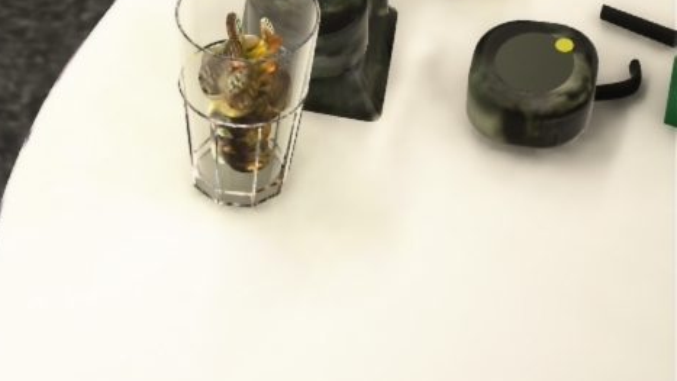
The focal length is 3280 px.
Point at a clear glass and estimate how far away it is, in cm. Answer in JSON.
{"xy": [261, 81], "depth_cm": 171.2}
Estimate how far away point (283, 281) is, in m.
1.748
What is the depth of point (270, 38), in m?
1.755
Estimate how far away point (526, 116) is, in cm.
180.0
